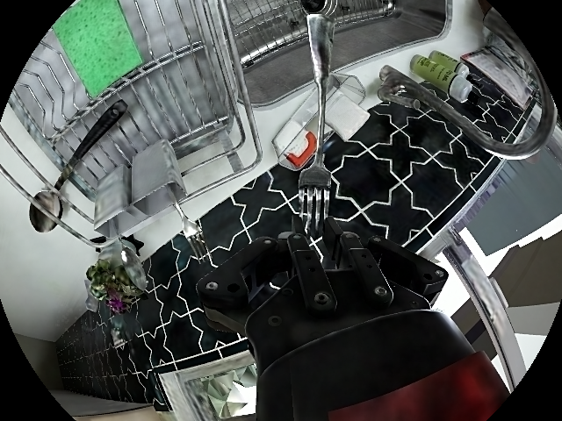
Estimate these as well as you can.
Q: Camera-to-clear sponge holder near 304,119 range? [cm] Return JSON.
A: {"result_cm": 34.5}
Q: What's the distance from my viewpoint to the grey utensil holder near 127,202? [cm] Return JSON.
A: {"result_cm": 22.7}
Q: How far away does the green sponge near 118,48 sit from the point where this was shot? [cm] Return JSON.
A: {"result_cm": 11.2}
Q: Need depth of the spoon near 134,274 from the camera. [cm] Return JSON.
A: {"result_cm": 24.9}
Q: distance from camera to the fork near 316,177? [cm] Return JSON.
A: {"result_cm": 15.8}
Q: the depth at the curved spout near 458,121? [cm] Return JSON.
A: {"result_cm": 25.9}
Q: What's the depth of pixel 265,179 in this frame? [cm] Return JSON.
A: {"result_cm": 46.6}
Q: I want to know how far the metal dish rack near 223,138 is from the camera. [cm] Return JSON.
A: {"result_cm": 30.4}
